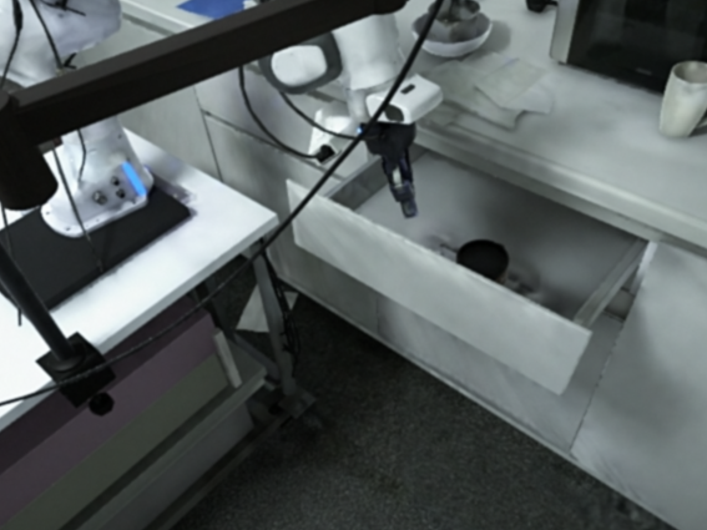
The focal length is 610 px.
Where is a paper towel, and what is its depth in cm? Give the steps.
Position in the image: (519, 92)
Endpoints: (489, 74), (553, 100)
Size in the image = √((553 − 489)² + (100 − 74)²) = 69 px
Physical size ≈ 13.6 cm
Depth = focal length × physical size ÷ size in the image = 610 × 13.6 ÷ 69 = 120.2 cm
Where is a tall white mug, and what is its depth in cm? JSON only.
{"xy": [692, 76], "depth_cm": 97.5}
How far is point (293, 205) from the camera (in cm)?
115.2
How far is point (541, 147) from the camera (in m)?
1.02
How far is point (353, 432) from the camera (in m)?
1.71
